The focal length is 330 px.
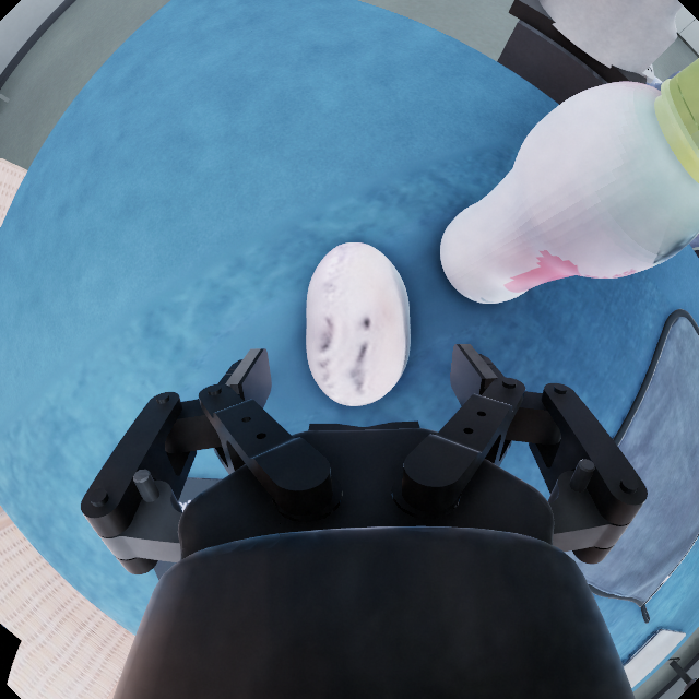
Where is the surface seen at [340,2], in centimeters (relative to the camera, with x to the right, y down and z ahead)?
(-0.9, -34.3, 19.7)

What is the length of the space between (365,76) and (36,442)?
466 mm

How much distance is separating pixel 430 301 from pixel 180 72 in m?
0.313

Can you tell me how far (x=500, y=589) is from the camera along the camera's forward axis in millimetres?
22

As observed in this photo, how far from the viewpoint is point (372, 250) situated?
7.58 inches

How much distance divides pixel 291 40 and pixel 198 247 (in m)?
0.211

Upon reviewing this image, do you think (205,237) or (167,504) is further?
(205,237)

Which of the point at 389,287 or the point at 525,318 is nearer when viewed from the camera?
the point at 389,287

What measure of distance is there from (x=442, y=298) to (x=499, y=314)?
43 mm

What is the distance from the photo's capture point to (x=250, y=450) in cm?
7.0

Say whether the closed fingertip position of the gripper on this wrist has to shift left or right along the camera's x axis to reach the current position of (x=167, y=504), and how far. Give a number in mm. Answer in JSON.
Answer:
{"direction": "left", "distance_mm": 51}

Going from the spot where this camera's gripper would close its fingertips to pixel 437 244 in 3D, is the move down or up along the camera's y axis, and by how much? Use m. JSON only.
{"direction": "up", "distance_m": 0.076}

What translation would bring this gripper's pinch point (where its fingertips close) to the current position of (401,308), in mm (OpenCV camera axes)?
(25, -29, 32)

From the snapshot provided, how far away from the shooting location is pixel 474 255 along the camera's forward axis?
159mm

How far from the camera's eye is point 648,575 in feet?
0.701

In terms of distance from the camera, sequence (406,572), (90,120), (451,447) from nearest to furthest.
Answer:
1. (406,572)
2. (451,447)
3. (90,120)

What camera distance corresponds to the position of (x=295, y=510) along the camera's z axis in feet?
0.192

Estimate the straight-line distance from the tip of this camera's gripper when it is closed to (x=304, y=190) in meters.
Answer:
0.132

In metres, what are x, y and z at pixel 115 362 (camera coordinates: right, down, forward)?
(-0.187, 0.010, 0.218)

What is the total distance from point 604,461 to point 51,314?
380mm

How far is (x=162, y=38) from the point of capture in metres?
0.201

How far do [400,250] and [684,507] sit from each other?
1.428 ft

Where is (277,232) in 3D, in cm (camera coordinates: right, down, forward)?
(-4.8, -8.0, 21.1)

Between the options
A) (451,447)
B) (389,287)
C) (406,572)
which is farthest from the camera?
(389,287)

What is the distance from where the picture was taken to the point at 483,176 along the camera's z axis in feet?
0.675

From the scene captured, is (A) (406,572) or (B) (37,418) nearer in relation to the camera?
(A) (406,572)

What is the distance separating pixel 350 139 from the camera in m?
0.206
